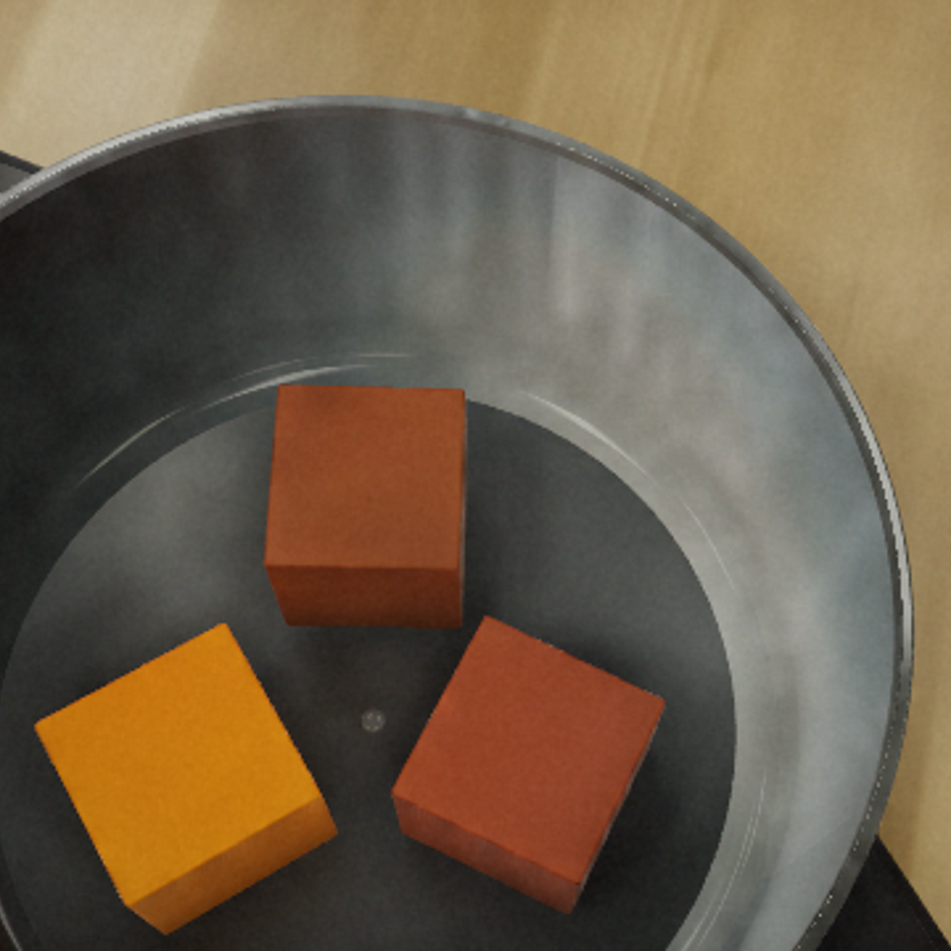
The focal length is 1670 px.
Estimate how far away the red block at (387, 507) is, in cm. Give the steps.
True size ≈ 2.5 cm
Edge pixels: (269, 504), (464, 509)
Size in pixels = √((464 - 269)² + (509 - 504)²) = 195 px
Distance = focal length · true size / size in pixels = 1670 · 2.5 / 195 = 21.4 cm
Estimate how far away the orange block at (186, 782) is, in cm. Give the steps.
True size ≈ 2.5 cm
Edge pixels: (90, 834), (285, 730)
Size in pixels = √((285 - 90)² + (834 - 730)²) = 221 px
Distance = focal length · true size / size in pixels = 1670 · 2.5 / 221 = 18.9 cm
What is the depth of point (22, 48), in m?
0.271
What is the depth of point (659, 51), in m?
0.281
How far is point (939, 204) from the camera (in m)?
0.274
